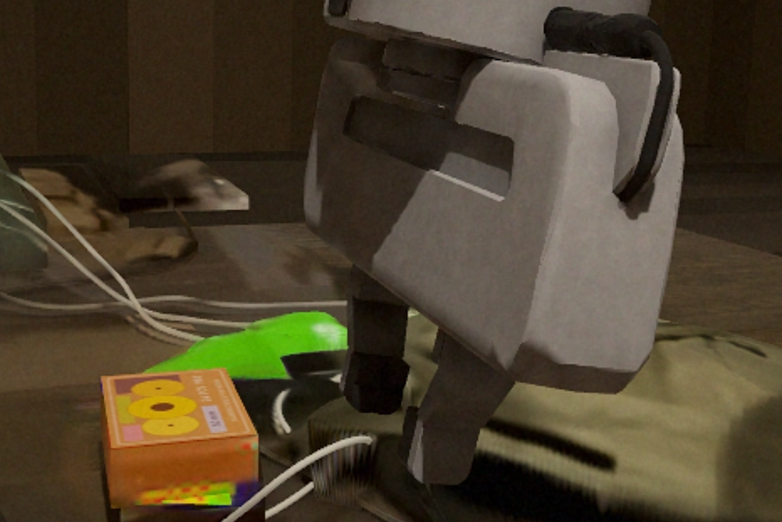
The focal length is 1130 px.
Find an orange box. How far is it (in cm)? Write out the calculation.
Position in the image: (202, 438)
Edges: (102, 443), (253, 426)
Size in the image = sqrt((253 - 102)^2 + (443 - 426)^2) = 152 px
Actual size ≈ 10.8 cm
Depth = focal length * actual size / size in the image = 1130 * 10.8 / 152 = 80.3 cm
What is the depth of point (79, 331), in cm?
123.2
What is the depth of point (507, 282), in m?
0.269
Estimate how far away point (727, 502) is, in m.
0.724
